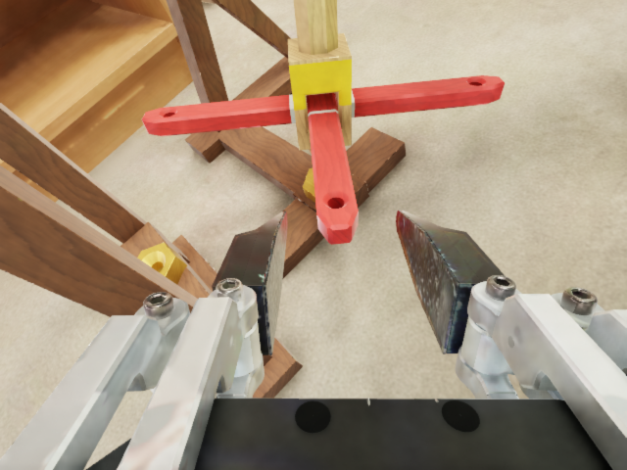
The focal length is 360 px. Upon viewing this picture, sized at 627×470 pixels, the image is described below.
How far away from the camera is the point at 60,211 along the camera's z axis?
0.11m

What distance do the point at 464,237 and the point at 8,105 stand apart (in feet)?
1.70

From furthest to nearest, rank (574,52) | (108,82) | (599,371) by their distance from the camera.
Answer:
(108,82), (574,52), (599,371)

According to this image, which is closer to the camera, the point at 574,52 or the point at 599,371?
the point at 599,371

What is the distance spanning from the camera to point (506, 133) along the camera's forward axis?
0.28 metres

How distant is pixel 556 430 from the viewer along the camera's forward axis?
0.04 m

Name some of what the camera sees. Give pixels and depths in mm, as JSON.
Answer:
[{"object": "spoke", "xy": [414, 94], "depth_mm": 219}]

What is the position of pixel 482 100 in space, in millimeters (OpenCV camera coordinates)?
(105, -84, 223)

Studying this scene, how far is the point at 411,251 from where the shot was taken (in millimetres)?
114

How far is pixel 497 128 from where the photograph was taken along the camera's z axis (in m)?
0.29

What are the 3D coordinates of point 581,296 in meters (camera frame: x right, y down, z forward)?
(0.051, 0.012, 0.068)

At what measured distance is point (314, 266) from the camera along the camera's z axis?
0.27m

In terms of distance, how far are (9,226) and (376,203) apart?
0.23 meters

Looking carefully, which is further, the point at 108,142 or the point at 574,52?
the point at 108,142

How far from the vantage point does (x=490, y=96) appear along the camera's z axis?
221mm

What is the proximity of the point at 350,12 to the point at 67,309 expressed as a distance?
0.45m

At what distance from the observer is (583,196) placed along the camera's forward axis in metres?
0.24

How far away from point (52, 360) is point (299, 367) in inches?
8.44
